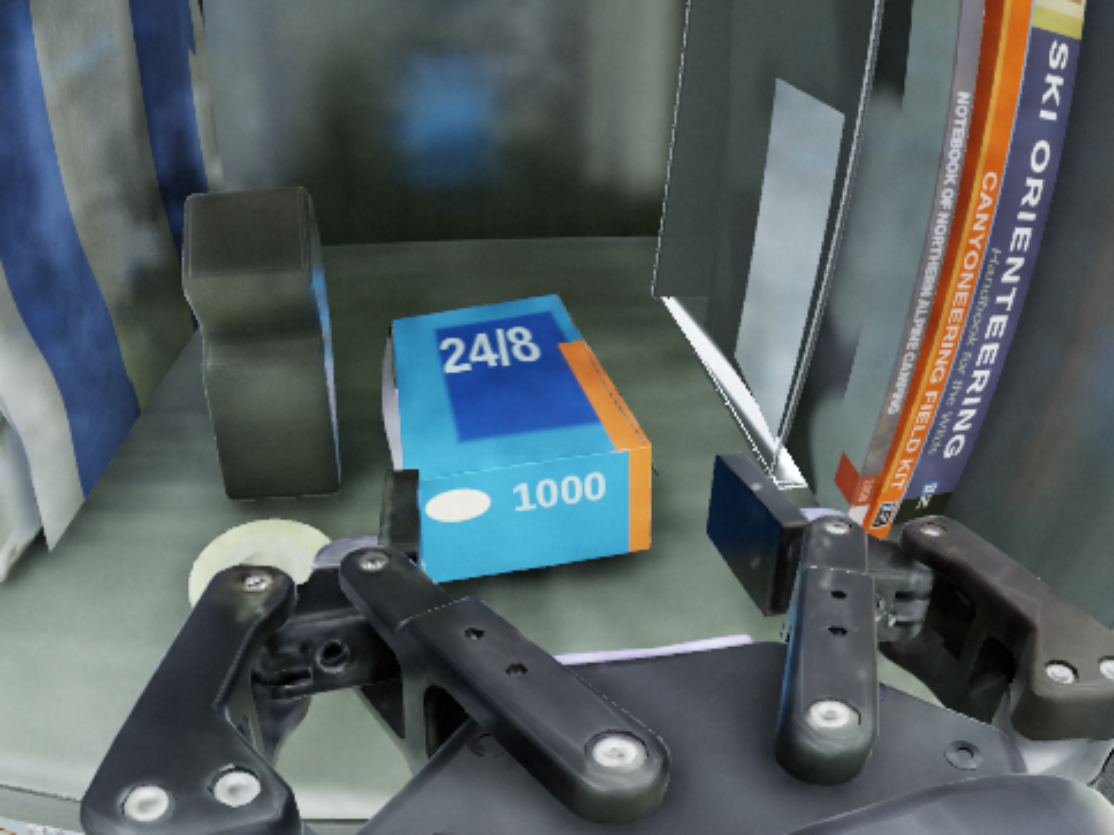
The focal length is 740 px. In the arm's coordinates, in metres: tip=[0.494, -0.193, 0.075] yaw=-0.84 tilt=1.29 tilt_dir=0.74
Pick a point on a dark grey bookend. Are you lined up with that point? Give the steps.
Dark grey bookend: at (749, 90)
Where the gripper would land, going straight down: (546, 645)
Gap right in the picture: about 0.094 m
Gap up in the picture: about 0.139 m
Picture right, in the arm's axes = (cos(yaw), sin(yaw)) = (cos(-0.84), sin(-0.84)) = (0.667, -0.745)
Picture up, in the arm's axes = (-sin(yaw), cos(yaw)) = (0.745, 0.667)
Move = gap right * picture right + gap up * picture up = 0.094 * (0.667, -0.745) + 0.139 * (0.745, 0.667) = (0.166, 0.023) m
Target = tip + move = (0.494, -0.193) + (0.166, 0.023) = (0.660, -0.170) m
Length of the move = sqrt(0.166^2 + 0.023^2) = 0.168 m
Lined up (within 0.02 m)? 0.168 >= 0.02, so no
